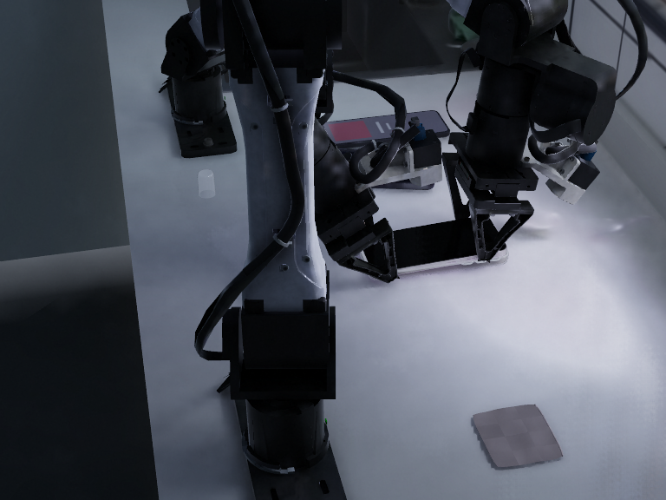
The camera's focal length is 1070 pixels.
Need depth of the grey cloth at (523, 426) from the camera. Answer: I'd say 90.5 cm.
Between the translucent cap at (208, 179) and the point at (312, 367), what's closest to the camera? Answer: The point at (312, 367), by the look of it.
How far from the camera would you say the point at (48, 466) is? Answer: Depth: 204.8 cm.
